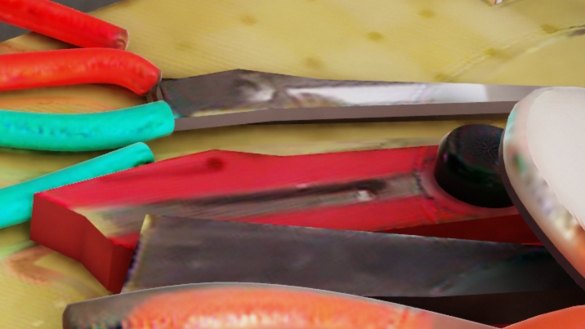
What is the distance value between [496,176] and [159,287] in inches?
4.11

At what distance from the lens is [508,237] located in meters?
0.482

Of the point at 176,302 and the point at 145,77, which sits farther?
the point at 145,77

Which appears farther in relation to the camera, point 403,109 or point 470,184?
point 403,109

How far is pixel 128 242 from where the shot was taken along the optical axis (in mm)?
447

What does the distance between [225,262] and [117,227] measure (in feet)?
0.110

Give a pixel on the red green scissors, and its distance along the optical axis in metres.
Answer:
(93, 66), 0.514 metres

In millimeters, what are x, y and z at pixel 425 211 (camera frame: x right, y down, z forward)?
(31, 11, 474)

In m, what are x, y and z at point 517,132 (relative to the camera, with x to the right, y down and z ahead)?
(0.046, -0.006, 0.409)

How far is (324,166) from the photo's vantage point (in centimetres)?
48.3

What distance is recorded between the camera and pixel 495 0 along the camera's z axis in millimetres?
587

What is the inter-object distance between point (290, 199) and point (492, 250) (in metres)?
0.053

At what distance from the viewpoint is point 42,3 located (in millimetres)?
532

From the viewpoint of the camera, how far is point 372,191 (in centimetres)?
47.7

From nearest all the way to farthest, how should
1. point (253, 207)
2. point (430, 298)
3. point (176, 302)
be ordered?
point (176, 302) < point (430, 298) < point (253, 207)

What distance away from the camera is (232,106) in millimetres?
506

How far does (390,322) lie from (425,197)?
0.076 meters

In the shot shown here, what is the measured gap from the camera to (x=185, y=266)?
16.81 inches
